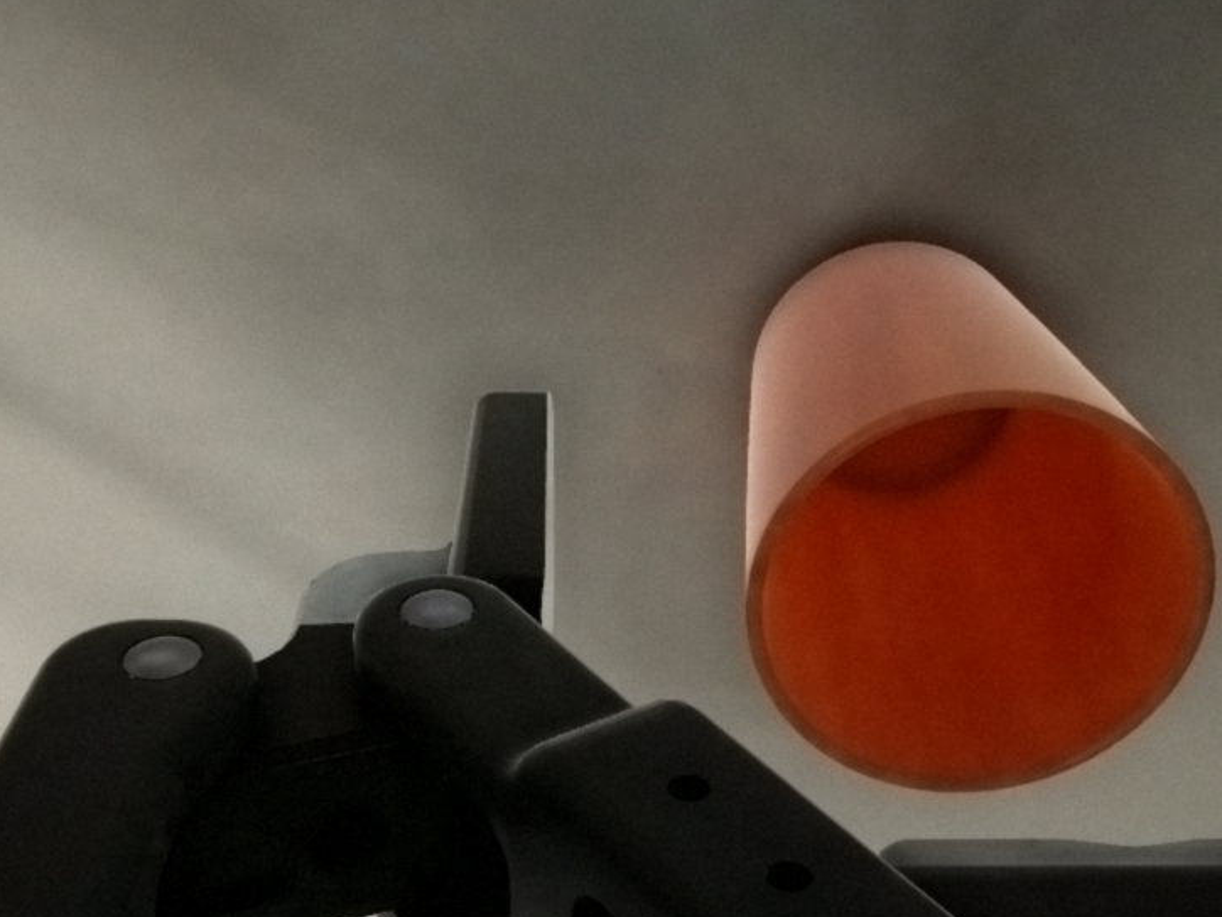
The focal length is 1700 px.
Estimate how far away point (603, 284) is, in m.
0.191
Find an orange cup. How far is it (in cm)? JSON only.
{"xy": [1016, 590], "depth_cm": 17.6}
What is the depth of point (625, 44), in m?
0.179
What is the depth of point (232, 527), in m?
0.206
